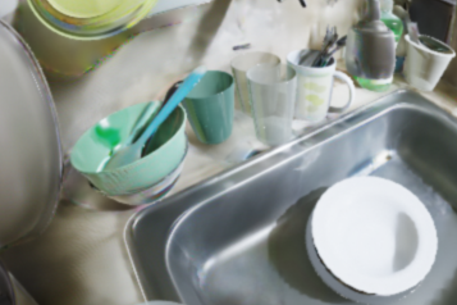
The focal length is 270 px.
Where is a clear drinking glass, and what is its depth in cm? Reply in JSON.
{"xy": [278, 109], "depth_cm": 35.4}
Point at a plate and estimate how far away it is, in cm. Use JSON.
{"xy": [329, 281], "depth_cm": 33.7}
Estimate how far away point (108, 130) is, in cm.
35.9
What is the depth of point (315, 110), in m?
0.42
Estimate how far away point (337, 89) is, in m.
0.51
